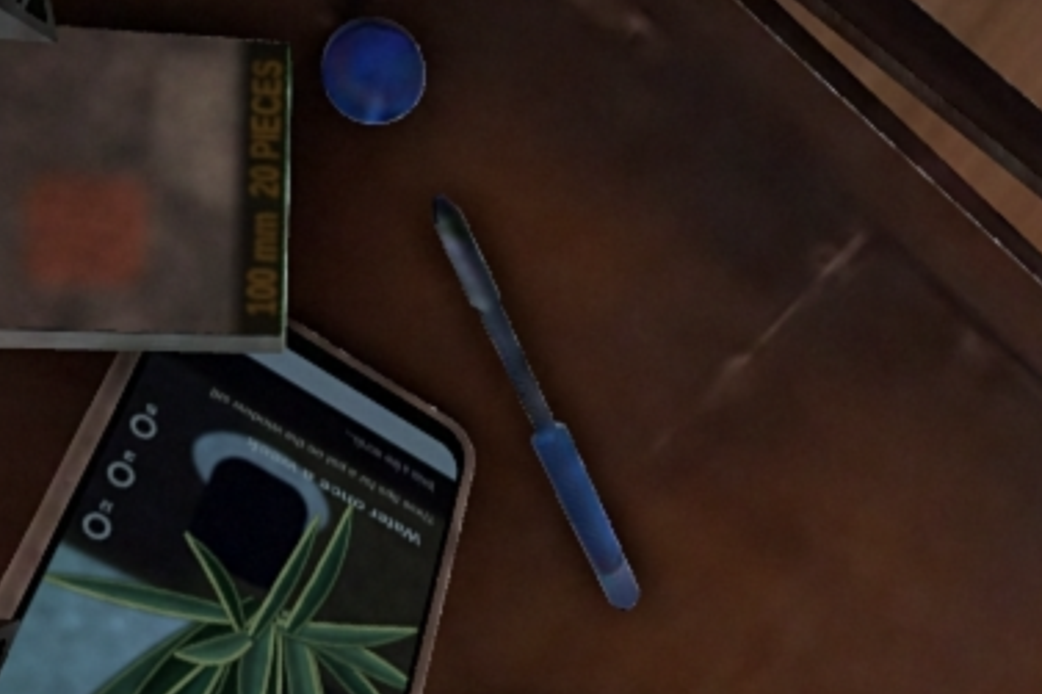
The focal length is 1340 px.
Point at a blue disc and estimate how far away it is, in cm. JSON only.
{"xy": [355, 56], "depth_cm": 25.9}
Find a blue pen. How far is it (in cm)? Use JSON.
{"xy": [620, 582], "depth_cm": 32.5}
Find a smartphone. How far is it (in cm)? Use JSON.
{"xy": [203, 689], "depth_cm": 23.0}
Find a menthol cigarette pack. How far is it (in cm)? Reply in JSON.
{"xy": [109, 167], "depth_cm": 23.5}
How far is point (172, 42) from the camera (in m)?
0.24
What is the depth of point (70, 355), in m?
0.28
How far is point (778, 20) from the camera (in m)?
0.40
